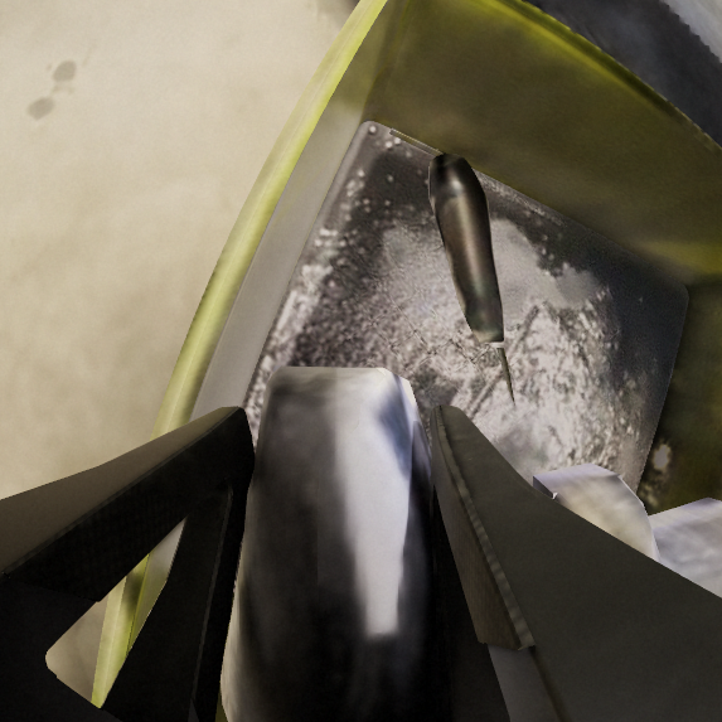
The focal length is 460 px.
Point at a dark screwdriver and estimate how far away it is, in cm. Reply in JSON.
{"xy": [473, 240], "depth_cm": 30.0}
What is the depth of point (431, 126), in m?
0.291
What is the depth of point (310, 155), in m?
0.166
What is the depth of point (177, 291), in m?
0.275
